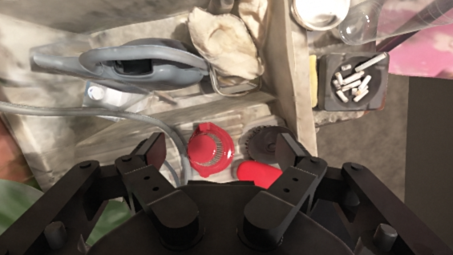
the clear plastic bottle @ (391, 7) alignment move from the gripper's centerline (centimetres): right 18.5; up 11.0
the large cream rag @ (229, 54) L/R of the jaws: right
remaining stroke from the gripper tips to the grey hose @ (68, 111) (centimetres): 18.0
up/down move to align with the large cream rag @ (229, 54) (tool frame) (centimetres): up 6.0
gripper centering move for the white round tub @ (322, 5) (centimetres): right 15.1; up 13.0
the grey hose @ (68, 111) left/right of gripper: left
